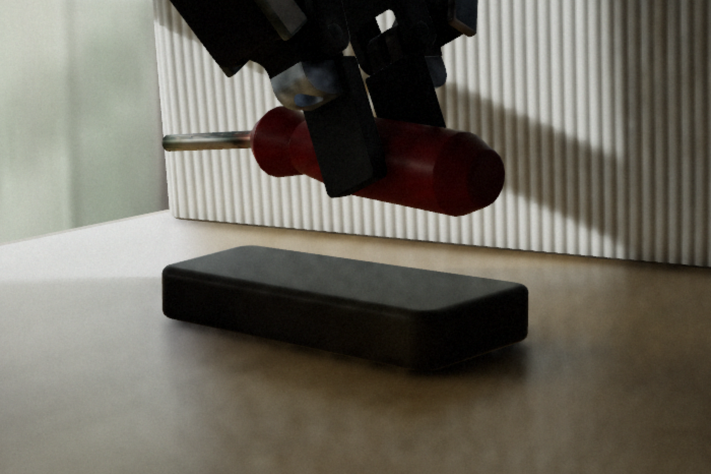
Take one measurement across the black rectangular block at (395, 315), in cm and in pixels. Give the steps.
Actual size ≈ 14.1 cm
Edge pixels: (161, 283), (526, 334)
Apparent size = √((526 − 161)² + (334 − 283)²) = 369 px
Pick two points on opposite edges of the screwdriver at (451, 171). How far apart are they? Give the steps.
Actual size ≈ 3.6 cm
Edge pixels: (385, 158), (503, 182)
Apparent size = √((503 − 385)² + (182 − 158)²) = 120 px
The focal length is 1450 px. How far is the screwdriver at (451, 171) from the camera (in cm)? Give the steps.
Depth = focal length × actual size ÷ apparent size = 1450 × 3.6 ÷ 120 = 43.5 cm
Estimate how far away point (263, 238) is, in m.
0.73
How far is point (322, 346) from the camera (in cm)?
49.9
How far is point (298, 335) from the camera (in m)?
0.51
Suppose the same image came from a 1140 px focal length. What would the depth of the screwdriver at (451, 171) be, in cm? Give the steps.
Depth = focal length × actual size ÷ apparent size = 1140 × 3.6 ÷ 120 = 34.2 cm
